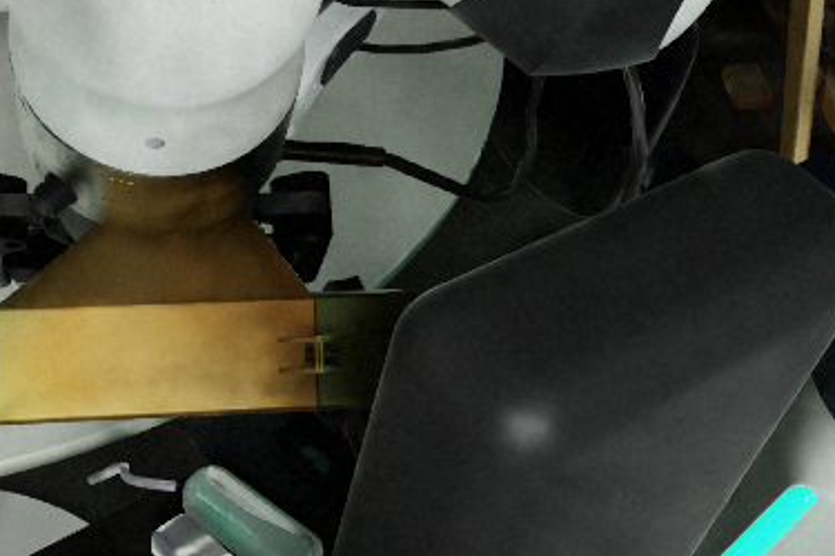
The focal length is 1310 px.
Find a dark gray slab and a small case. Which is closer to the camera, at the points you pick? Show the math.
Dark gray slab: at (526, 528), depth: about 25.6 cm
Small case: at (277, 545), depth: about 53.4 cm
Depths: 25.6 < 53.4
Answer: dark gray slab
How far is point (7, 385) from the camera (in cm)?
40.6
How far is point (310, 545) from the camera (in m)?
0.54
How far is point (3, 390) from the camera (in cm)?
40.5
